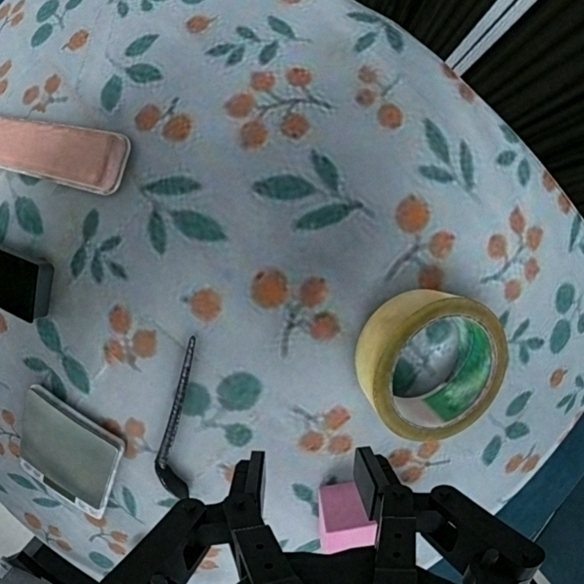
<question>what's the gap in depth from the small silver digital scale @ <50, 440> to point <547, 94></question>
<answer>6 inches.</answer>
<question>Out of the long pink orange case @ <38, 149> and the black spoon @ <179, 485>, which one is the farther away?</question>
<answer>The black spoon.</answer>
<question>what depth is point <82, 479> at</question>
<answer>9 inches.</answer>
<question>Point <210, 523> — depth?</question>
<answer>4 inches.</answer>
